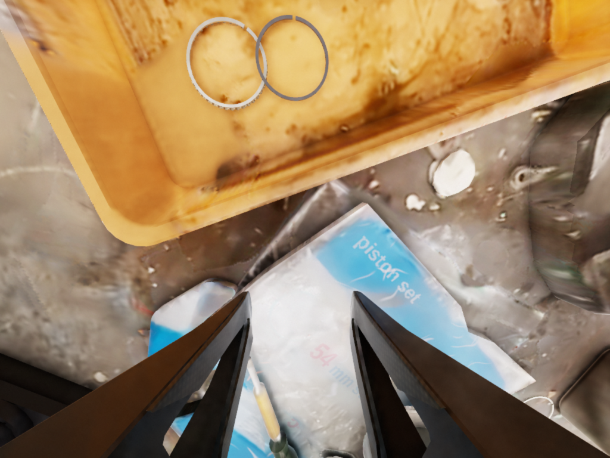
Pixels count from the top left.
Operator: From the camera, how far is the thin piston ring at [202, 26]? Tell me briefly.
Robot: It's roughly 13.4 centimetres from the lens.
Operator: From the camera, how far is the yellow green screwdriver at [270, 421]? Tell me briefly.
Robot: It's roughly 18.6 centimetres from the lens.
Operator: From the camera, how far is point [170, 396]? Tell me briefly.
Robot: It's roughly 4.0 centimetres from the lens.
